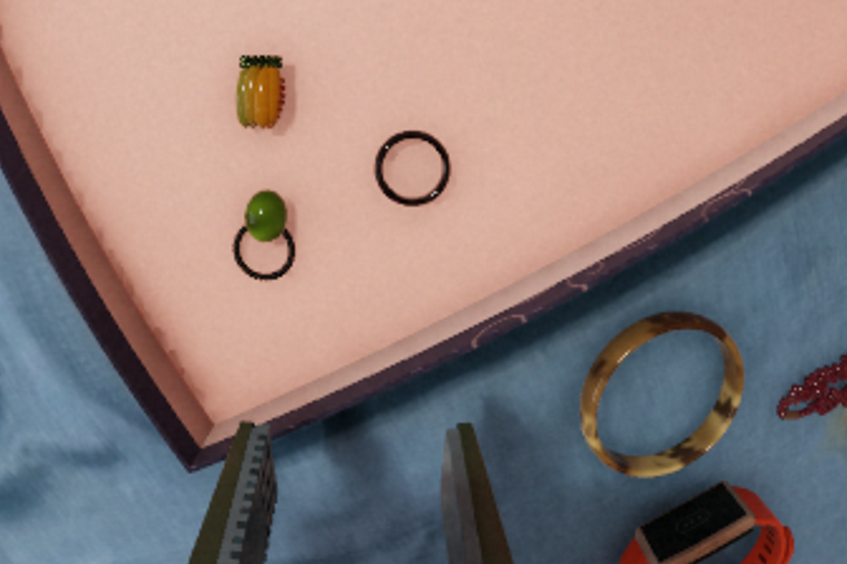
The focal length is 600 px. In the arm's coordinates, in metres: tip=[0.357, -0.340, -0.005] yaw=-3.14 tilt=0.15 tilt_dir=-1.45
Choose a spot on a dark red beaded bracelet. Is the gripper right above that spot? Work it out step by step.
Dark red beaded bracelet: at (833, 396)
Going straight down, the gripper lands at: (362, 378)
Gap right in the picture ≈ 0.191 m
Gap up in the picture ≈ -0.020 m
Picture right, in the arm's axes = (cos(yaw), sin(yaw)) = (cos(-3.14), sin(-3.14)) = (-1.000, -0.002)
Picture up, in the arm's axes = (-sin(yaw), cos(yaw)) = (0.002, -1.000)
Move = gap right × picture right + gap up × picture up = 0.191 × (-1.000, -0.002) + (-0.020) × (0.002, -1.000) = (-0.191, 0.020) m
New position = tip + move = (0.357, -0.340) + (-0.191, 0.020) = (0.166, -0.320) m
Length of the move = √((-0.191)² + 0.020²) = 0.192 m
Lined up (within 0.02 m)? 0.192 ≥ 0.02, so no
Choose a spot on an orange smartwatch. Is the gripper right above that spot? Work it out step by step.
Orange smartwatch: at (734, 504)
Going straight down, the gripper lands at: (362, 378)
Gap right in the picture ≈ 0.140 m
Gap up in the picture ≈ -0.053 m
Picture right, in the arm's axes = (cos(yaw), sin(yaw)) = (cos(-3.14), sin(-3.14)) = (-1.000, -0.002)
Picture up, in the arm's axes = (-sin(yaw), cos(yaw)) = (0.002, -1.000)
Move = gap right × picture right + gap up × picture up = 0.140 × (-1.000, -0.002) + (-0.053) × (0.002, -1.000) = (-0.140, 0.053) m
New position = tip + move = (0.357, -0.340) + (-0.140, 0.053) = (0.217, -0.287) m
Length of the move = √((-0.140)² + 0.053²) = 0.150 m
Lined up (within 0.02 m)? 0.150 ≥ 0.02, so no
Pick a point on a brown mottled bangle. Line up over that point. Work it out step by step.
Brown mottled bangle: at (704, 441)
Going straight down, the gripper lands at: (362, 378)
Gap right in the picture ≈ 0.123 m
Gap up in the picture ≈ -0.027 m
Picture right, in the arm's axes = (cos(yaw), sin(yaw)) = (cos(-3.14), sin(-3.14)) = (-1.000, -0.002)
Picture up, in the arm's axes = (-sin(yaw), cos(yaw)) = (0.002, -1.000)
Move = gap right × picture right + gap up × picture up = 0.123 × (-1.000, -0.002) + (-0.027) × (0.002, -1.000) = (-0.123, 0.027) m
New position = tip + move = (0.357, -0.340) + (-0.123, 0.027) = (0.234, -0.313) m
Length of the move = √((-0.123)² + 0.027²) = 0.126 m
Lined up before the move (within 0.02 m)? 0.126 ≥ 0.02, so no
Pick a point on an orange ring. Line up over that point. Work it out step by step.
Orange ring: at (260, 74)
Going straight down, the gripper lands at: (362, 378)
Gap right in the picture ≈ -0.028 m
Gap up in the picture ≈ 0.095 m
Picture right, in the arm's axes = (cos(yaw), sin(yaw)) = (cos(-3.14), sin(-3.14)) = (-1.000, -0.002)
Picture up, in the arm's axes = (-sin(yaw), cos(yaw)) = (0.002, -1.000)
Move = gap right × picture right + gap up × picture up = -0.028 × (-1.000, -0.002) + 0.095 × (0.002, -1.000) = (0.028, -0.095) m
New position = tip + move = (0.357, -0.340) + (0.028, -0.095) = (0.385, -0.435) m
Length of the move = √(0.028² + (-0.095)²) = 0.099 m
Lined up before the move (within 0.02 m)? 0.099 ≥ 0.02, so no
